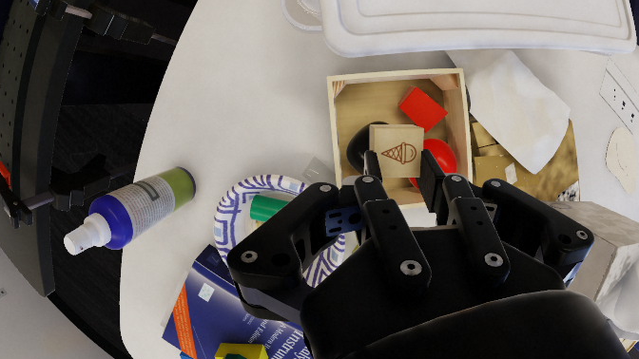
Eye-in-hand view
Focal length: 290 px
Prompt: How much more must the gripper move forward for its fingers to be level with the flat beige cutout located at column 616, row 147?
Response: 141 millimeters

Prompt: Measured only along the gripper's pointing direction, how far away from the fingertips is the white napkin located at column 537, row 115?
Response: 91 millimeters

Prompt: Say the move that gets the fingers lined up with the spray bottle located at column 135, row 198.
Response: left: 219 millimeters and down: 50 millimeters

Prompt: To grab the flat beige cutout located at column 616, row 147, do I steer left or right?
Response: right

Prompt: Find the gripper displacement, left-right and up-down in the camera view, that aligns it with the white napkin located at column 537, row 115.
Response: right: 169 millimeters and up: 10 millimeters

Prompt: How far does the hand have to reach forward to get level with the spray bottle located at column 135, row 198?
Response: 18 millimeters

